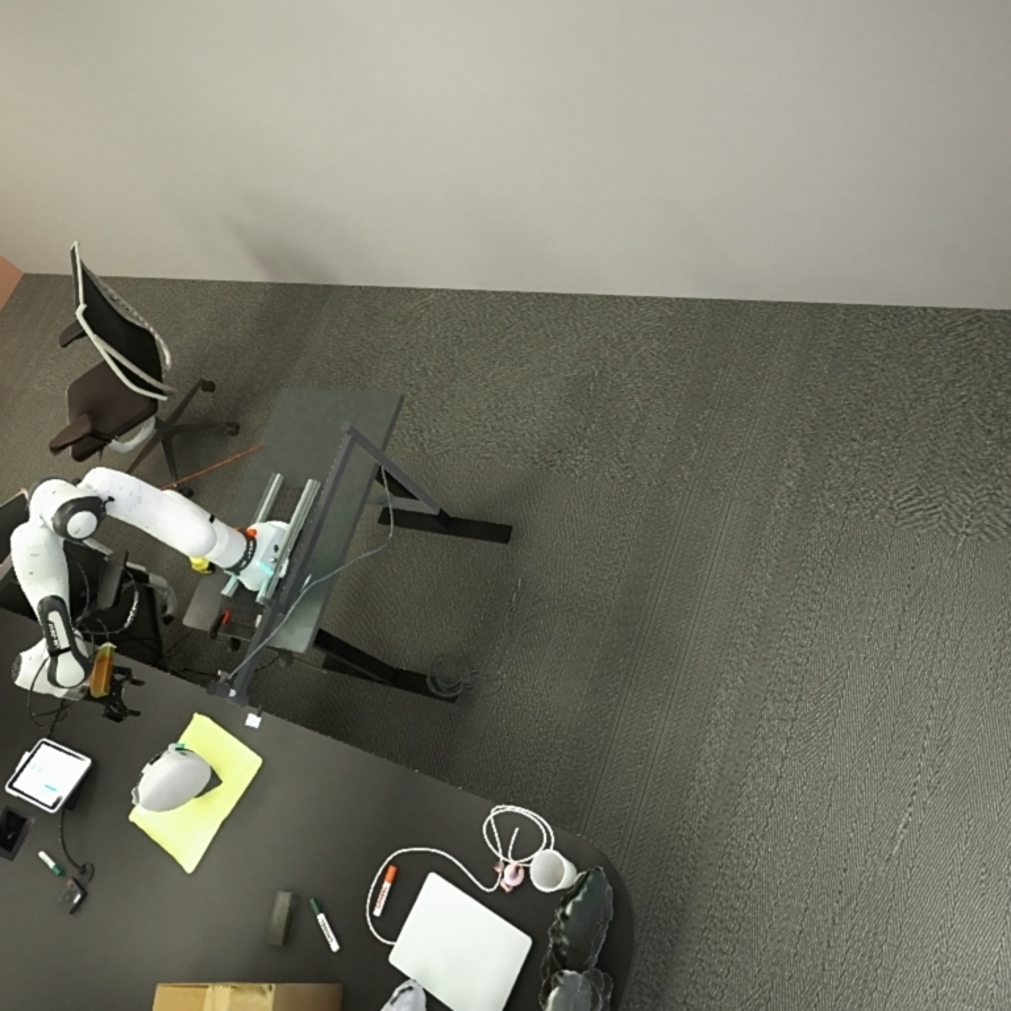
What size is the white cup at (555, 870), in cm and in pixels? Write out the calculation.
Physical size ≈ 10.9 cm
Endpoints: (530, 870), (576, 870)
Size in the image = 576 - 530 = 46 px
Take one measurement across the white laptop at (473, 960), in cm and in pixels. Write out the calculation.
Physical size ≈ 31.2 cm
Endpoints: (408, 917), (514, 988)
Size in the image = sqrt((514 - 408)^2 + (988 - 917)^2) = 128 px
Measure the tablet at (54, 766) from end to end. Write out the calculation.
Physical size ≈ 19.2 cm
Endpoints: (36, 805), (64, 746)
Size in the image = sqrt((64 - 36)^2 + (805 - 746)^2) = 65 px
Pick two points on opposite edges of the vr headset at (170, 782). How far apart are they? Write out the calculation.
Physical size ≈ 16.0 cm
Endpoints: (151, 759), (186, 802)
Size in the image = sqrt((186 - 151)^2 + (802 - 759)^2) = 55 px
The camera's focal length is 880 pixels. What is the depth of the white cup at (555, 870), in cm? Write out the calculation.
Distance from the camera = focal length * physical size / size in the image = 880 * 10.9 / 46 = 208.5 cm
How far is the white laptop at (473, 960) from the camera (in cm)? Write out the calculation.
Distance from the camera = focal length * physical size / size in the image = 880 * 31.2 / 128 = 214.5 cm
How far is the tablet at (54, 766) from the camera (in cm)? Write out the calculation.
Distance from the camera = focal length * physical size / size in the image = 880 * 19.2 / 65 = 259.9 cm
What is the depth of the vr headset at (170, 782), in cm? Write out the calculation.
Distance from the camera = focal length * physical size / size in the image = 880 * 16.0 / 55 = 256.0 cm
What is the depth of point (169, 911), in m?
2.419
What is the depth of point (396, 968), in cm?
209.0
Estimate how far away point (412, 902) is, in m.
2.144
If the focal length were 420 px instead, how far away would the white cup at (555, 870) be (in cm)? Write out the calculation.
Distance from the camera = focal length * physical size / size in the image = 420 * 10.9 / 46 = 99.5 cm
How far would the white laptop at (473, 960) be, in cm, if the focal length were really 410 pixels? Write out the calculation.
Distance from the camera = focal length * physical size / size in the image = 410 * 31.2 / 128 = 99.9 cm
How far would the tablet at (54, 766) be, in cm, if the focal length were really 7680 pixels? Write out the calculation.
Distance from the camera = focal length * physical size / size in the image = 7680 * 19.2 / 65 = 2268.6 cm
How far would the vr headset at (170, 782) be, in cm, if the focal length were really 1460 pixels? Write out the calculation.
Distance from the camera = focal length * physical size / size in the image = 1460 * 16.0 / 55 = 424.7 cm
